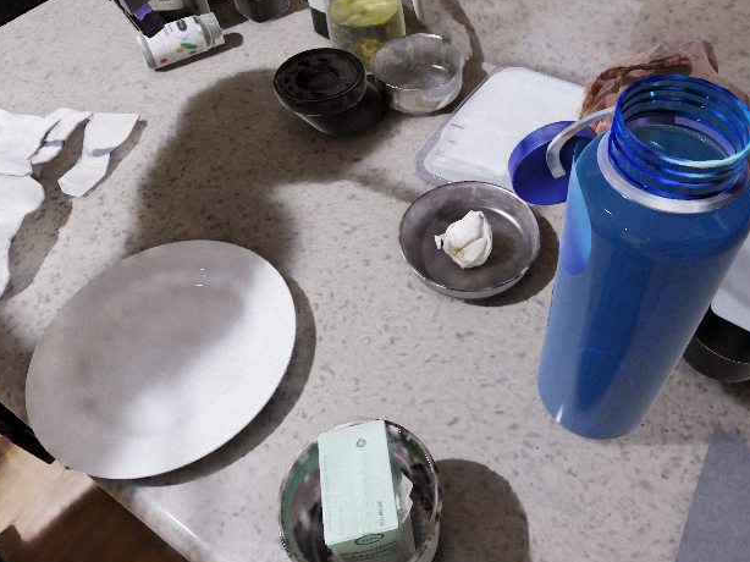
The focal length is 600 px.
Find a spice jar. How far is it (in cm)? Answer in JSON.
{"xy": [158, 49], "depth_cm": 75.8}
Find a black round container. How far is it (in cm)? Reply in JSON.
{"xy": [331, 94], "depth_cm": 64.4}
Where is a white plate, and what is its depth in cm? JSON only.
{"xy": [159, 358], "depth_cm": 51.5}
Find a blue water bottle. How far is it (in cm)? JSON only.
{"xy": [650, 297], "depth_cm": 29.9}
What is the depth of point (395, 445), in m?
0.410
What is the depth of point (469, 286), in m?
0.551
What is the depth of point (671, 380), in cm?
48.7
